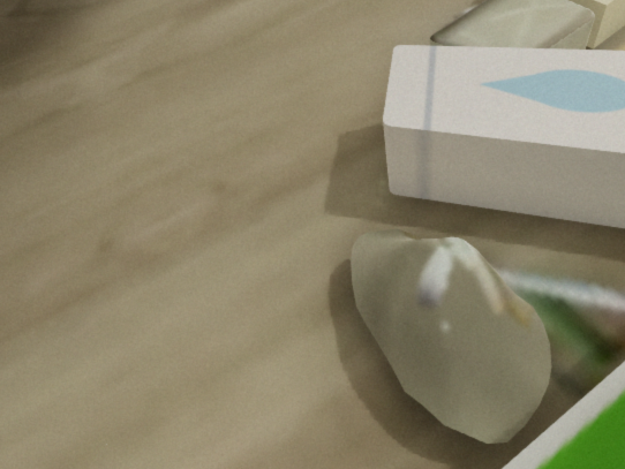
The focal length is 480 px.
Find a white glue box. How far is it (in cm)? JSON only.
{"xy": [603, 149], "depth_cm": 12.5}
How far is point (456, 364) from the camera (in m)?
0.11
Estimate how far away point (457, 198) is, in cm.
15.6
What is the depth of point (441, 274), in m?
0.12
